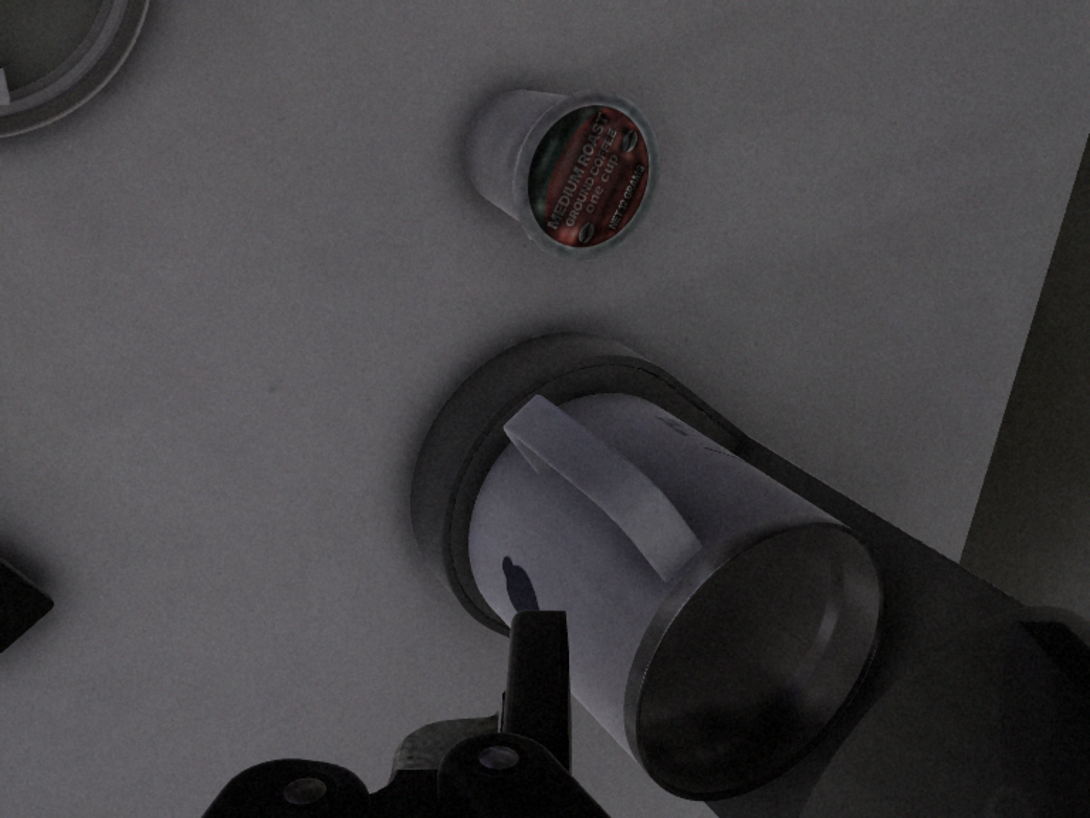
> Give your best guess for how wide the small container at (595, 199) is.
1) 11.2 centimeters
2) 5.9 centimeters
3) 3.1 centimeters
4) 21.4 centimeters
2
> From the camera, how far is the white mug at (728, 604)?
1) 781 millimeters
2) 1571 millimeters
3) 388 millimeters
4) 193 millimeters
3
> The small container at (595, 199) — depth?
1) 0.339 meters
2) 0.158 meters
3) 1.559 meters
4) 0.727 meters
1
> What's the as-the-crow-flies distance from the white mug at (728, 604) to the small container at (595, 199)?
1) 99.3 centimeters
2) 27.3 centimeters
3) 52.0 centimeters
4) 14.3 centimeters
4
